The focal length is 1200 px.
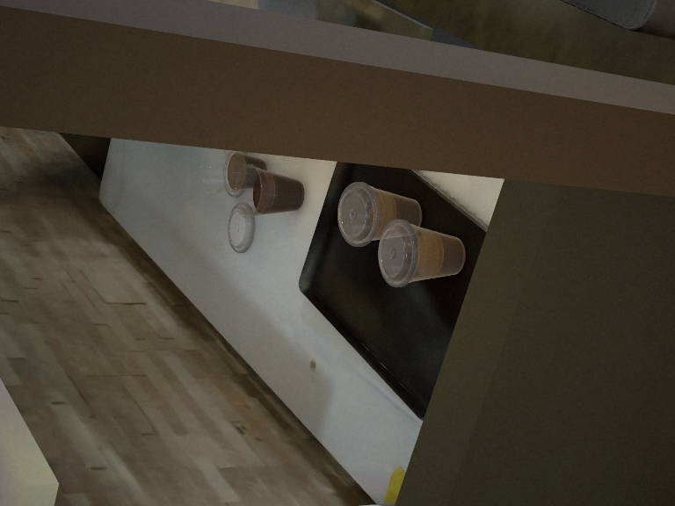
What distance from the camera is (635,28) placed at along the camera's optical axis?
7.100 ft

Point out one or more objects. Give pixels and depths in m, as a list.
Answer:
- clear plastic lid (402, 242): 1.619 m

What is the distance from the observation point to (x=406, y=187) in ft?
5.909

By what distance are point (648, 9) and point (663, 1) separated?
29mm

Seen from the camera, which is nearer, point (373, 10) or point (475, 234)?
point (475, 234)

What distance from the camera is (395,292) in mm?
1811

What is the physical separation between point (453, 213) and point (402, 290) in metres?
0.161

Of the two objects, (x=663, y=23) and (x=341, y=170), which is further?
(x=663, y=23)

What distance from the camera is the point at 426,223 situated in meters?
1.756

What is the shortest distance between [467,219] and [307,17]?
391 mm

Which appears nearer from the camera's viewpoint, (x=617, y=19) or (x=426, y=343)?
(x=426, y=343)

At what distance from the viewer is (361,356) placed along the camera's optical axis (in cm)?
184.8

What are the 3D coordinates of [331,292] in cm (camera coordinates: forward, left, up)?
(195.6, 0.9, -6.4)

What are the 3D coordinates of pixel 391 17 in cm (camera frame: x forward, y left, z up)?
(206.0, -9.3, 40.7)

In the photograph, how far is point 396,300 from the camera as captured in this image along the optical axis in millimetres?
1809

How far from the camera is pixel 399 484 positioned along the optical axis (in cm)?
178.7

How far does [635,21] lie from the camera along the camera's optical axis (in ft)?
7.098

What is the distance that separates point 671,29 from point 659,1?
7.8cm
